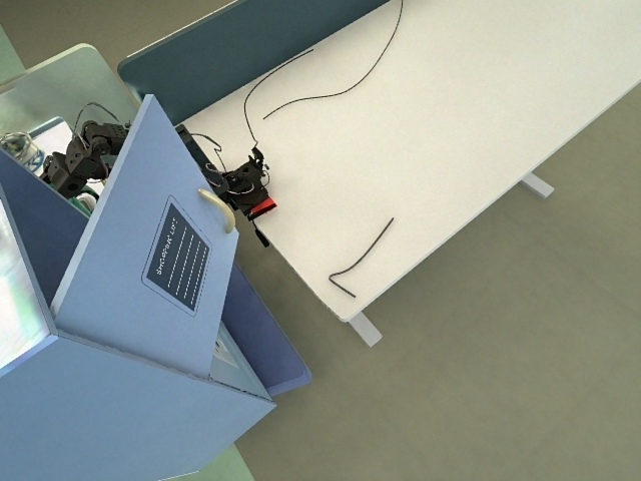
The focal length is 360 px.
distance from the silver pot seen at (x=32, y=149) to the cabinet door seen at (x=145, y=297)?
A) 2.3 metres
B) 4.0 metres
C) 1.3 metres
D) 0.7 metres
D
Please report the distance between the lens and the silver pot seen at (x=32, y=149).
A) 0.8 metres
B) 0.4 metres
A
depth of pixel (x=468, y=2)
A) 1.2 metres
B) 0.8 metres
A
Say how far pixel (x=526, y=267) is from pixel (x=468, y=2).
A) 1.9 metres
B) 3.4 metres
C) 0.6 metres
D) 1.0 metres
D
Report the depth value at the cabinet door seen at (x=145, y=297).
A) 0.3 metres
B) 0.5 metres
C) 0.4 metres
C
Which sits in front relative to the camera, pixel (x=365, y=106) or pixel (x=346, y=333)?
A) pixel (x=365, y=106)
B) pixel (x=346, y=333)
A
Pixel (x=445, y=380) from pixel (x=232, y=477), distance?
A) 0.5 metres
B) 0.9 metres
B
